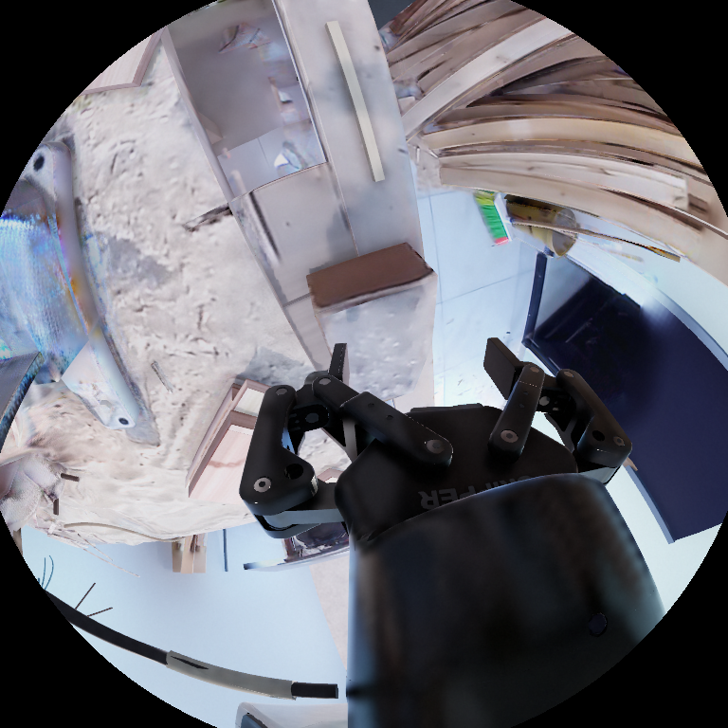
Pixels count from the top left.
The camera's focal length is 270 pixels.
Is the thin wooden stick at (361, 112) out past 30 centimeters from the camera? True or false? False.
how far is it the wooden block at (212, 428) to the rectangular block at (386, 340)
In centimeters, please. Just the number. 21.0
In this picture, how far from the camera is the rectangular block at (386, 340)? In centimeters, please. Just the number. 22.1
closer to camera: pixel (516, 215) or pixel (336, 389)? pixel (336, 389)
